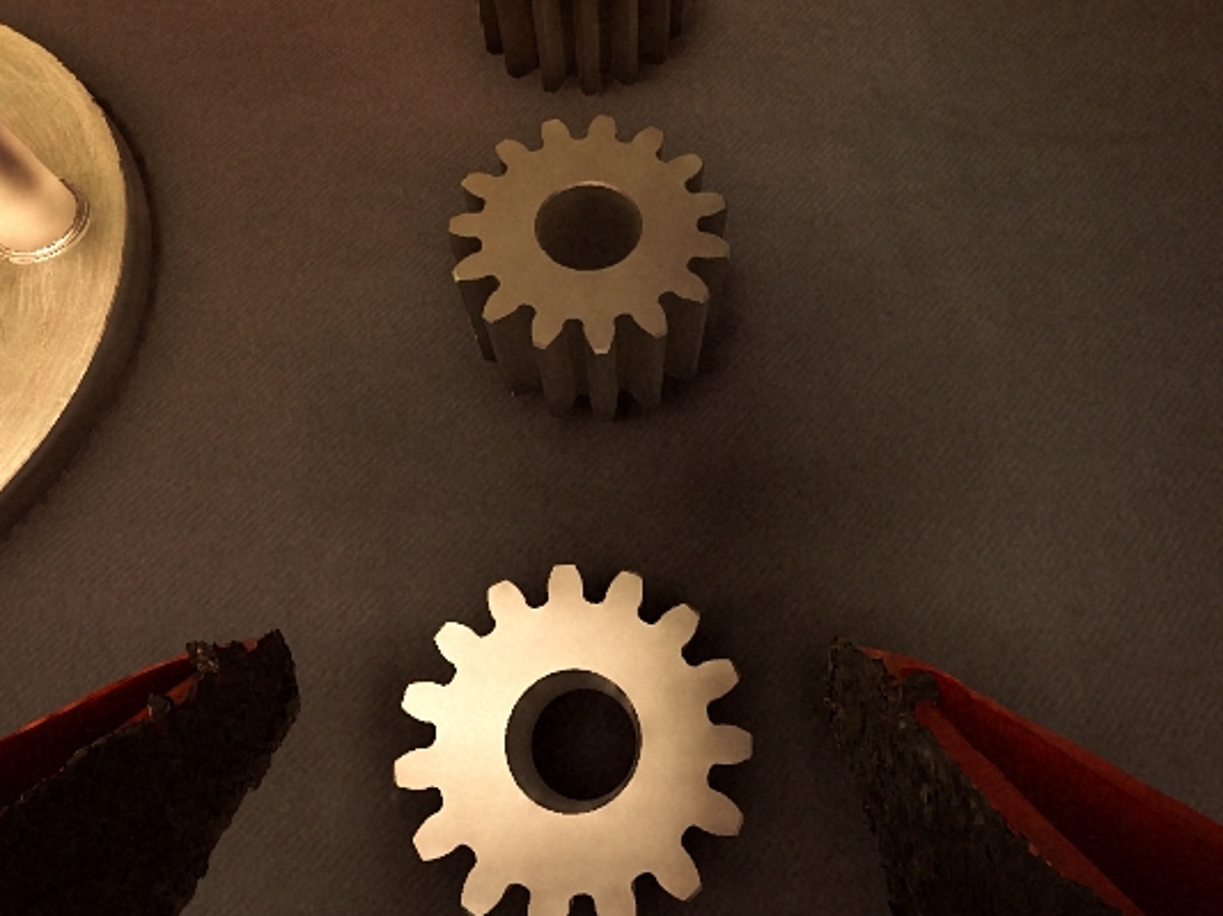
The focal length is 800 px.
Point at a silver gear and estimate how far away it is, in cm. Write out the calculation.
Position in the image: (549, 272)
Edge pixels: (583, 137), (597, 419)
Span in pixels = √((597 − 583)² + (419 − 137)²) = 282 px
Physical span ≈ 4.4 cm
Depth = focal length × physical span ÷ span in pixels = 800 × 4.4 ÷ 282 = 12.5 cm
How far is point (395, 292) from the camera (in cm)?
14.4
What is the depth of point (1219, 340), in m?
0.14
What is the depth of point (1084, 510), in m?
0.13
